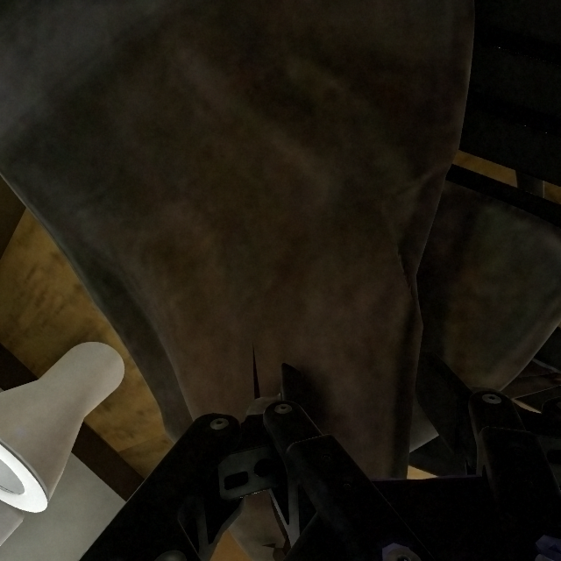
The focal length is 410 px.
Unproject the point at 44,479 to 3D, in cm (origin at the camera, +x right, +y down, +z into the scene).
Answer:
(-58.5, 49.2, 101.2)

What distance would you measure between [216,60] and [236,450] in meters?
0.162

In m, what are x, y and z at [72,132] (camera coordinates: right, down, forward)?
(-0.111, -0.079, 0.219)

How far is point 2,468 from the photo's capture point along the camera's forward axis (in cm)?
124.2

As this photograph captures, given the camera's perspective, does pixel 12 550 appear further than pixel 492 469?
Yes

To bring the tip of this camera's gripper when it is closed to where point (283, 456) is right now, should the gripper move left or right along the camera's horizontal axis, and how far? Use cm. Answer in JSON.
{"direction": "left", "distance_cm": 3.0}

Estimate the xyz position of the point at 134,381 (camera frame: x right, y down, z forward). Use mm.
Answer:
(-487, 338, 1363)

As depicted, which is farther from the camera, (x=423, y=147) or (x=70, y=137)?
(x=70, y=137)

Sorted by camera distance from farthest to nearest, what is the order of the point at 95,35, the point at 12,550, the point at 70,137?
the point at 12,550
the point at 70,137
the point at 95,35

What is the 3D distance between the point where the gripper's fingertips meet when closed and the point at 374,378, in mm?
40

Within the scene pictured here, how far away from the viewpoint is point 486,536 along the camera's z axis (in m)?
0.076

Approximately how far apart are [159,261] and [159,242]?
1.2 centimetres

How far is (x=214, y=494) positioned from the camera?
0.370ft

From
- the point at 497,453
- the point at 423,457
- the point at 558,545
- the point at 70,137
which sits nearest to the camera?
the point at 558,545

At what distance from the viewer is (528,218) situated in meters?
0.167

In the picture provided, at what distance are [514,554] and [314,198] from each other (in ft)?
0.426

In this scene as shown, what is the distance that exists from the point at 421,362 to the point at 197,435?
0.093m

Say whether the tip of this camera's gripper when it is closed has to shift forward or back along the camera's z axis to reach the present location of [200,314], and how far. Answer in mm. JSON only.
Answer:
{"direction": "forward", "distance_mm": 35}

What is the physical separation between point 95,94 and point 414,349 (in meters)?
0.195

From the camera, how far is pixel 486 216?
0.574ft

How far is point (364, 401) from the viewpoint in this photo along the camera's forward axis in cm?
12.9

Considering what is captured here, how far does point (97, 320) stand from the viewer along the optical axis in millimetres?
1253

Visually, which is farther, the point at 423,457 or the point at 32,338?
the point at 32,338

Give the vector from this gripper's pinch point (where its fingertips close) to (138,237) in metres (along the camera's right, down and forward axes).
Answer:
(-0.109, -0.062, 0.055)

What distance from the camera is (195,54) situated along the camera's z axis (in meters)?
0.181

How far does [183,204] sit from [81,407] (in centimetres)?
118.6

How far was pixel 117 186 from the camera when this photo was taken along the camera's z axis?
0.225m
